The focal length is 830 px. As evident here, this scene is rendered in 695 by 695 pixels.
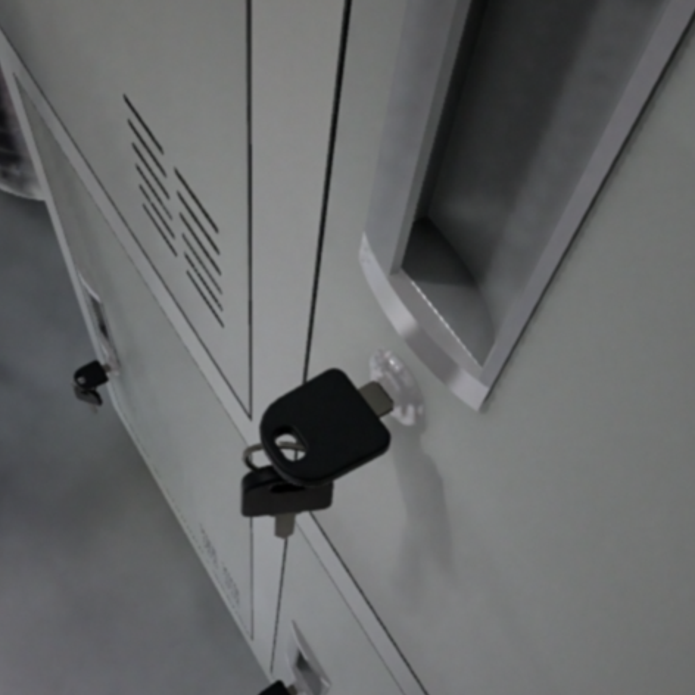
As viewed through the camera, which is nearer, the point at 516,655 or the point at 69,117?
the point at 516,655

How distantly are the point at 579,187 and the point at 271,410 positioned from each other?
93 millimetres

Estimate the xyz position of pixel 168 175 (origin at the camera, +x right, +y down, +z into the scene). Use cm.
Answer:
(-5.9, -5.7, 27.8)

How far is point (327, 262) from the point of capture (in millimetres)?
192

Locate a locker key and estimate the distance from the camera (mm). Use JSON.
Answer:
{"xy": [329, 436], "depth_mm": 176}

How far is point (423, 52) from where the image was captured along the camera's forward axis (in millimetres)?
119

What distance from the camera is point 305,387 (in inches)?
7.20

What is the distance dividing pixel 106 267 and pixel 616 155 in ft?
1.392

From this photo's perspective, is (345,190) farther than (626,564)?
Yes

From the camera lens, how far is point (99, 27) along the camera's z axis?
0.884ft

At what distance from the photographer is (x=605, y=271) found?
0.110m

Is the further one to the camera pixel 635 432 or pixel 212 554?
pixel 212 554

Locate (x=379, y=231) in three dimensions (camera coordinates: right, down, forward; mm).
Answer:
(6, -22, 157)

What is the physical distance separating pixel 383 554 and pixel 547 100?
17.0 cm

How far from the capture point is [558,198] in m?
0.124

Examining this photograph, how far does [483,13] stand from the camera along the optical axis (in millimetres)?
127

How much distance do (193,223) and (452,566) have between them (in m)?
0.141

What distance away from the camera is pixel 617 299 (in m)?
0.111
